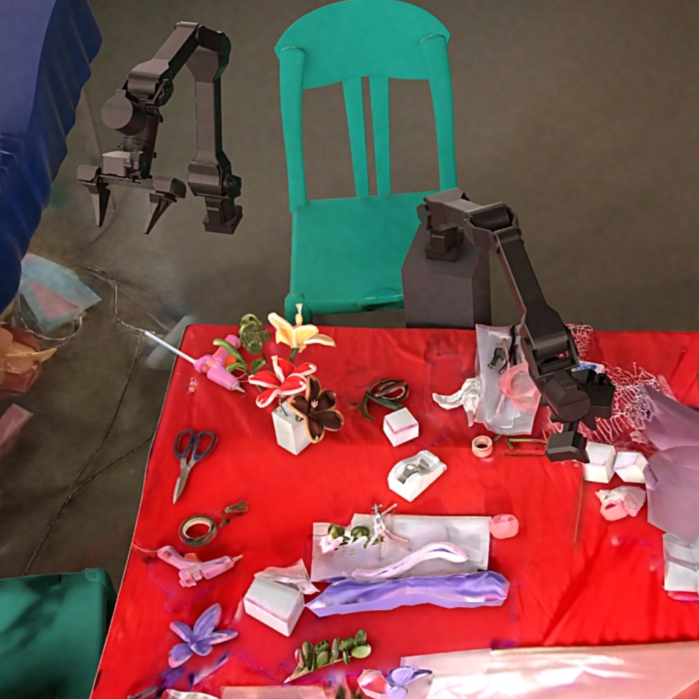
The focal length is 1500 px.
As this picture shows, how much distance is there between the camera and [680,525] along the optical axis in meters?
2.50

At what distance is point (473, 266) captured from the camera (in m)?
2.87

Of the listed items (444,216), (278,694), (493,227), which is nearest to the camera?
(278,694)

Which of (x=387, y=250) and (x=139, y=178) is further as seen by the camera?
(x=387, y=250)

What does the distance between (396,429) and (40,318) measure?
1.44 metres

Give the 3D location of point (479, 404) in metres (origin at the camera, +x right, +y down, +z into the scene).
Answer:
(0.237, 0.101, 2.729)

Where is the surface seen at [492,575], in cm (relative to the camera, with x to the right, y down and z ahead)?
(23.4, 37.0, 243.8)

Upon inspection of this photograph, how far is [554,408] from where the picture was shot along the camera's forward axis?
7.855 feet

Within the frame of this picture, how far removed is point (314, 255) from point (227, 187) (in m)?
0.40

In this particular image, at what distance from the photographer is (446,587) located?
2.42m

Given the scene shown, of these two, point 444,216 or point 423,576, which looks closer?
point 423,576

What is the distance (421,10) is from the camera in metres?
3.22

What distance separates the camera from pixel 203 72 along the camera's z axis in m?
2.83

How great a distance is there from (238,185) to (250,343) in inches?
17.71

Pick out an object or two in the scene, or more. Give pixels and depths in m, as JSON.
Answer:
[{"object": "white tape dispenser", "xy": [412, 480], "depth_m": 2.595}]

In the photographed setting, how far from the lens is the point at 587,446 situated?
260.0 centimetres

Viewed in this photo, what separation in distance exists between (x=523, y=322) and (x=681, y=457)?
0.42m

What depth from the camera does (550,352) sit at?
7.918ft
